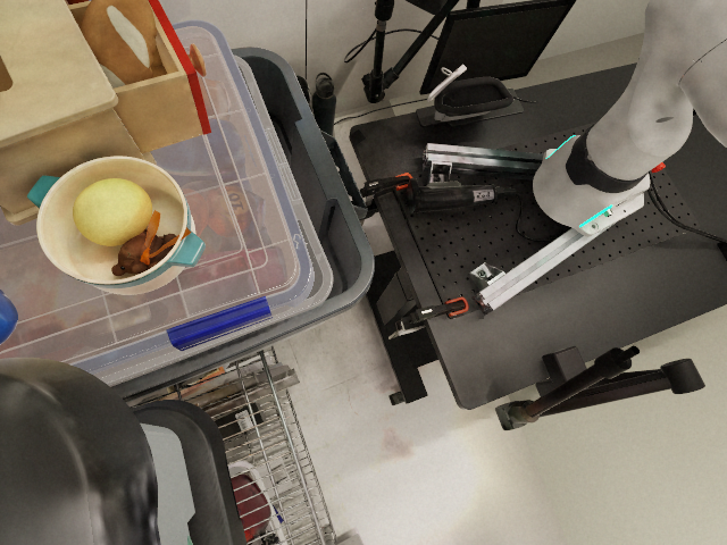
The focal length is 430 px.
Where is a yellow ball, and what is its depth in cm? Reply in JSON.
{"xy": [128, 217], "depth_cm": 39.0}
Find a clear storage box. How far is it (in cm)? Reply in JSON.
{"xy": [131, 363], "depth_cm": 42.4}
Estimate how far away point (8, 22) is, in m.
0.372
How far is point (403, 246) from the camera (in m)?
0.810
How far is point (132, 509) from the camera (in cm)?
16.9
